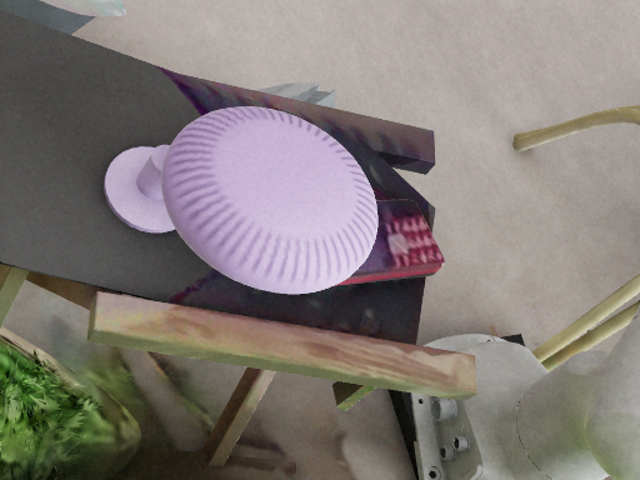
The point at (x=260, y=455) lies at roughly 125.1cm from the camera.
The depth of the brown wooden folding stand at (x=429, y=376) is 96.1cm.
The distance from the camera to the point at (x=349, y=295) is 98.1cm.
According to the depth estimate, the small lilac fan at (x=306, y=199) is 86.5cm from the camera.
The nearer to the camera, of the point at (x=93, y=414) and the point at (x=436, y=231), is the point at (x=93, y=414).
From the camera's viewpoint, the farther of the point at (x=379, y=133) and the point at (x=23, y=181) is the point at (x=379, y=133).
